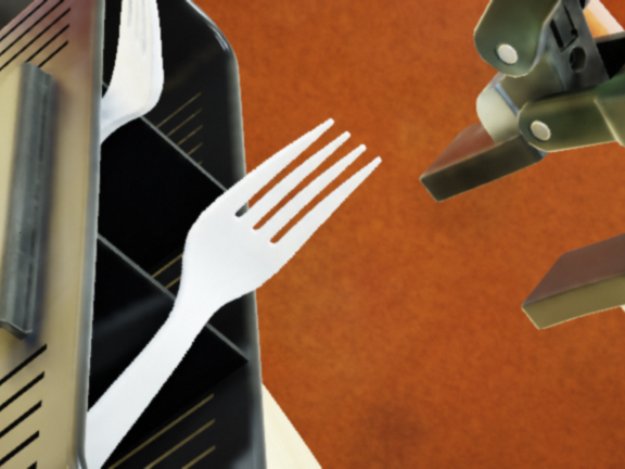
Measured from the camera, the closer of the spot at pixel (426, 222) and the spot at pixel (313, 194) is the spot at pixel (313, 194).
The camera sees the white fork at pixel (230, 251) at a depth of 19 inches.
In this image, the depth of the spot at pixel (324, 355) is roughly 59 inches.
The Euclidean distance from the white fork at pixel (230, 251) to the spot at pixel (37, 122) measures 3 inches.
From where the picture was taken, the spot at pixel (444, 372) is about 58 inches away.
